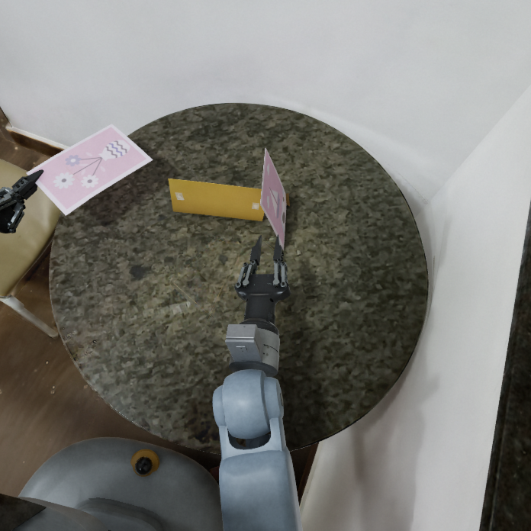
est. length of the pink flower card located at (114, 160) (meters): 0.19
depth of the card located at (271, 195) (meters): 0.88
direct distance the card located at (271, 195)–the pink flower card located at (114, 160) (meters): 0.31
